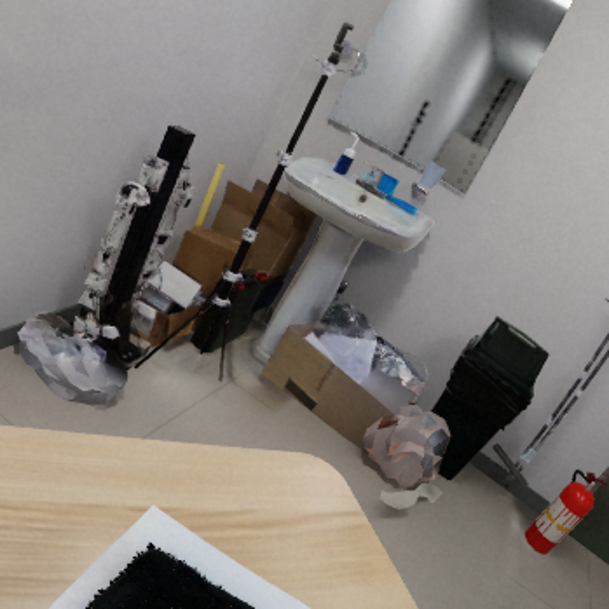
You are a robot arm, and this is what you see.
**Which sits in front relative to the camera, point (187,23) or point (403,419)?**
point (187,23)

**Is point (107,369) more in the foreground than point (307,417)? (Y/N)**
Y

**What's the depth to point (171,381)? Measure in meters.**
1.83

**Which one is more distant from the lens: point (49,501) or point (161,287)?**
point (161,287)

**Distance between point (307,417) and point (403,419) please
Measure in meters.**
0.35

